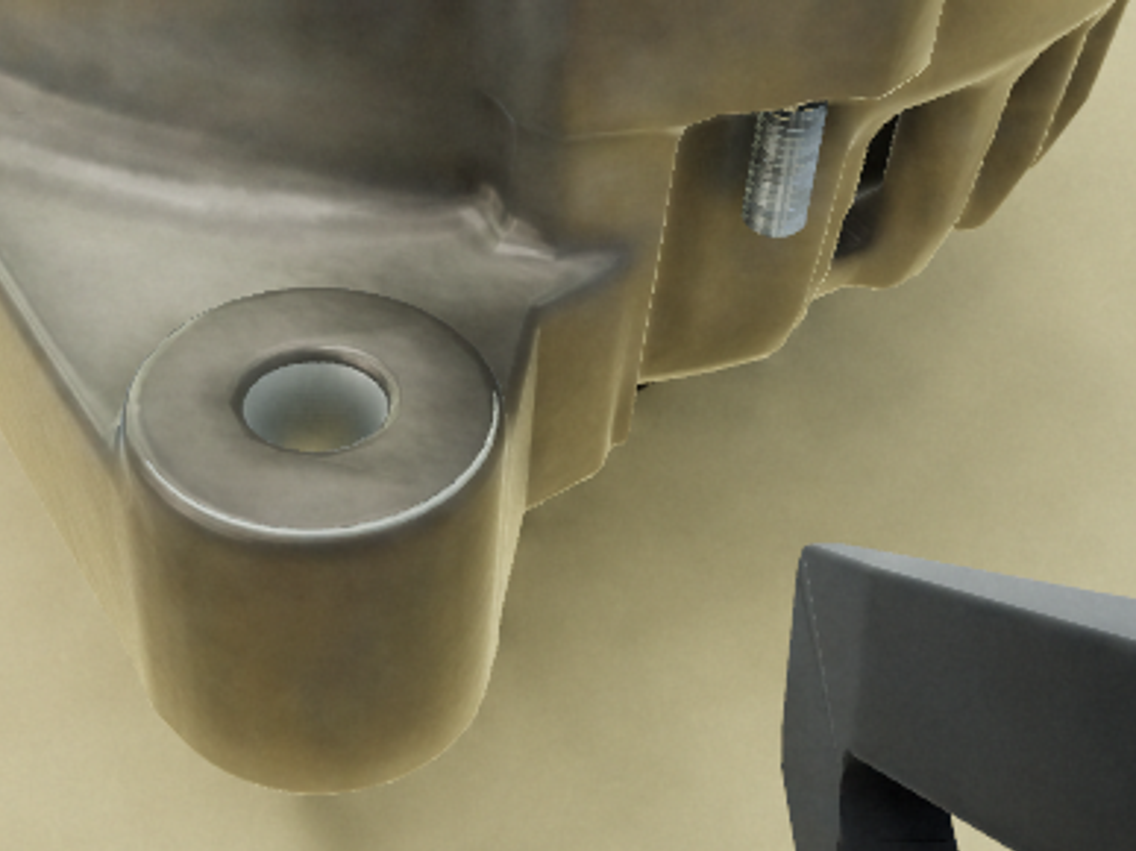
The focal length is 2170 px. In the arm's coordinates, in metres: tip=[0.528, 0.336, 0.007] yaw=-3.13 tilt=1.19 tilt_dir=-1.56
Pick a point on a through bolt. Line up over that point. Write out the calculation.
Through bolt: at (779, 174)
Spot straight below the gripper: below the picture
Offset right in the picture ≈ 0.033 m
Offset up in the picture ≈ 0.046 m
Picture right, in the arm's axes = (cos(yaw), sin(yaw)) = (cos(-3.13), sin(-3.13)) = (-1.000, -0.012)
Picture up, in the arm's axes = (-sin(yaw), cos(yaw)) = (0.012, -1.000)
Move = offset right × picture right + offset up × picture up = 0.033 × (-1.000, -0.012) + 0.046 × (0.012, -1.000) = (-0.032, -0.046) m
New position = tip + move = (0.528, 0.336) + (-0.032, -0.046) = (0.496, 0.290) m
Length of the move = √((-0.032)² + (-0.046)²) = 0.056 m
Lined up before the move (within 0.02 m)? 0.056 ≥ 0.02, so no
